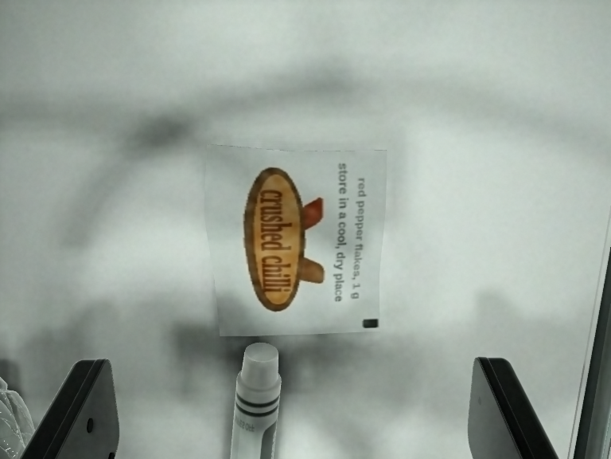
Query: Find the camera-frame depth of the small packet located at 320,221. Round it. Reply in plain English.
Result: In this image, the depth of the small packet located at 320,221 is roughly 17 centimeters.
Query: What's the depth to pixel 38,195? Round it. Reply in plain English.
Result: Pixel 38,195 lies at roughly 17 centimeters from the camera.
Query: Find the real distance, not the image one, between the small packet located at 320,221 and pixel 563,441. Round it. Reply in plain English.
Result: A straight line from the small packet located at 320,221 to pixel 563,441 would be 12 centimeters long.
